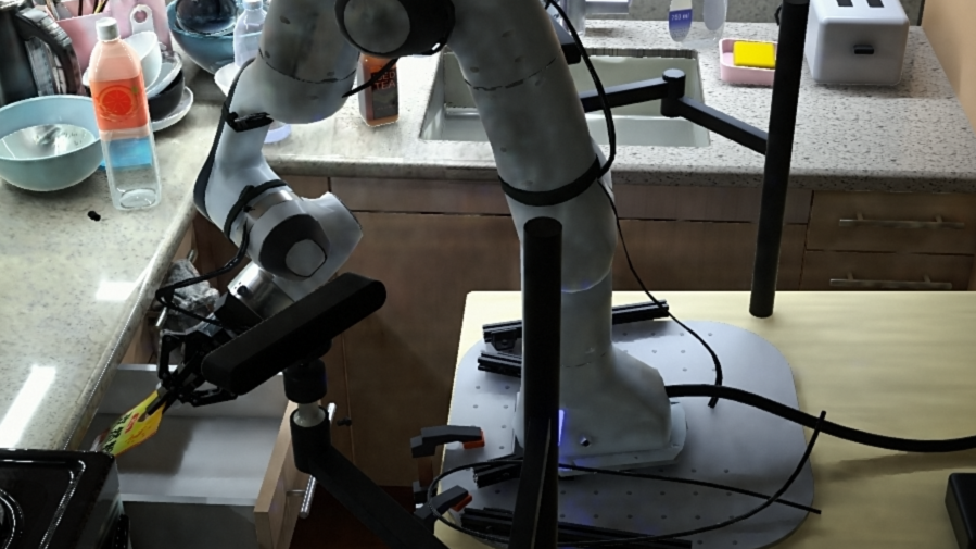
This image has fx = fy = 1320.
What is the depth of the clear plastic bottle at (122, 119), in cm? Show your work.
Real size ≈ 27.6 cm
Edge pixels: (109, 40), (138, 208)
Apparent size = √((138 − 109)² + (208 − 40)²) = 170 px
Distance from the camera = focal length × real size ÷ apparent size = 1320 × 27.6 ÷ 170 = 214.3 cm
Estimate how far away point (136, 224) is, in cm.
204.7
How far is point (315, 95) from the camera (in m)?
1.436
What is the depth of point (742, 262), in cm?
230.7
